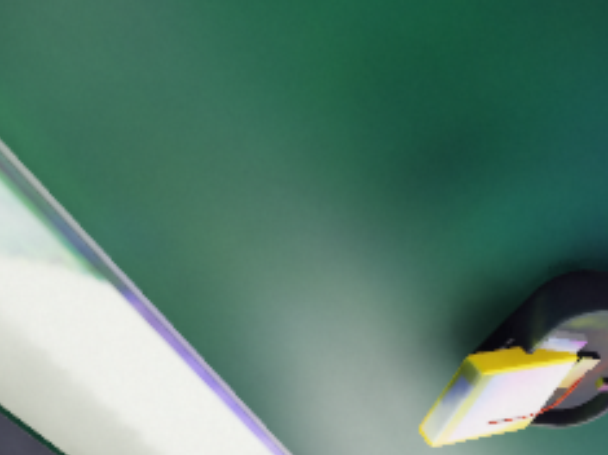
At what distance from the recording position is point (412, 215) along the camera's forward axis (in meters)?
0.25

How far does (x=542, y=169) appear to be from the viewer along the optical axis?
0.816 ft

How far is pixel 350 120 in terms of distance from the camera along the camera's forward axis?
22.5cm

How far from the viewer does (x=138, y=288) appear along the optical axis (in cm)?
25.3

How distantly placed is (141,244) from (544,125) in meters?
0.08

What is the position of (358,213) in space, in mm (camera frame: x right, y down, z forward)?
(11, -3, 248)

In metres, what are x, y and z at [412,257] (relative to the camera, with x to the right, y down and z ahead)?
(0.024, 0.007, 0.264)

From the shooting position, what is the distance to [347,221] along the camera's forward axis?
0.818 feet

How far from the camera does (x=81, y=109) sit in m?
0.21

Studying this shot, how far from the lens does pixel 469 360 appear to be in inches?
10.62

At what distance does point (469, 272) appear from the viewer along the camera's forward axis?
273 millimetres

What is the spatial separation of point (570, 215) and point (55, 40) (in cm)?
12.3

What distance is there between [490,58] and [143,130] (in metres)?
0.06

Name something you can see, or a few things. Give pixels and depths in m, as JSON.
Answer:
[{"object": "black case", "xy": [573, 319], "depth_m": 0.270}]

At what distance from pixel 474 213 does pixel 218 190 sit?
2.26 inches
